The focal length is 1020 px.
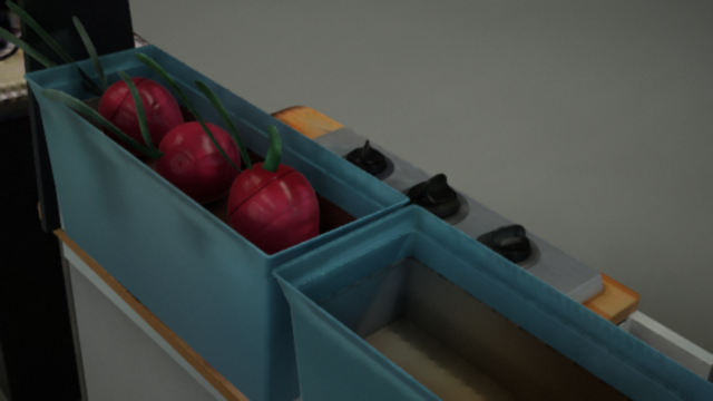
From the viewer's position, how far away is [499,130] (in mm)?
2161

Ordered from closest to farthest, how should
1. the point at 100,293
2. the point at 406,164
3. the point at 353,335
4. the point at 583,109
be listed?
the point at 353,335, the point at 100,293, the point at 406,164, the point at 583,109

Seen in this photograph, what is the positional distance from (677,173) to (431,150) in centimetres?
49.5

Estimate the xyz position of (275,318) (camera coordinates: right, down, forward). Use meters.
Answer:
(-0.042, 0.061, 0.530)

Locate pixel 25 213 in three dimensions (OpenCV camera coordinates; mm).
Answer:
(-407, 16, 1248)

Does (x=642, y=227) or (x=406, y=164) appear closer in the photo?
(x=406, y=164)

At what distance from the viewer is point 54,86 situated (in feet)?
2.186

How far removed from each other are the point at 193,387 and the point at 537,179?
4.504ft

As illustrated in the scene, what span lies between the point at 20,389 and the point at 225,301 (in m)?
0.932

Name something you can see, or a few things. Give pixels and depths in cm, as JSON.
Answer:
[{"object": "red radish", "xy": [273, 213], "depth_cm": 55.0}]

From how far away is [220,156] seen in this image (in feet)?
1.963

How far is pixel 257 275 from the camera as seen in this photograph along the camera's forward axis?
0.517m

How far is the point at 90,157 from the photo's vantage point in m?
0.627

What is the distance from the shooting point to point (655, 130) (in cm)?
218.7

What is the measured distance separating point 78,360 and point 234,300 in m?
0.394

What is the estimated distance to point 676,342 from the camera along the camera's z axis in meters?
0.732

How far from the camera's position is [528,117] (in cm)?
221.8

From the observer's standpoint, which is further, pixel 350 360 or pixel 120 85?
pixel 120 85
